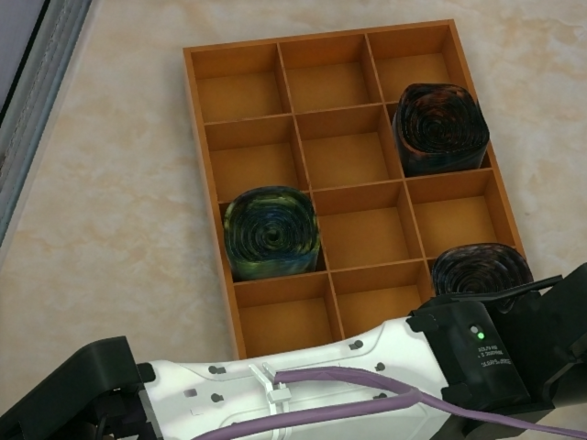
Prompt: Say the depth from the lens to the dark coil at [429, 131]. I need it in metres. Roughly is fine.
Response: 1.3

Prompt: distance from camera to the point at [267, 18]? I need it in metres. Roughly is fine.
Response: 1.4

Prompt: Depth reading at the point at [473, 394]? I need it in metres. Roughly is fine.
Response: 0.8

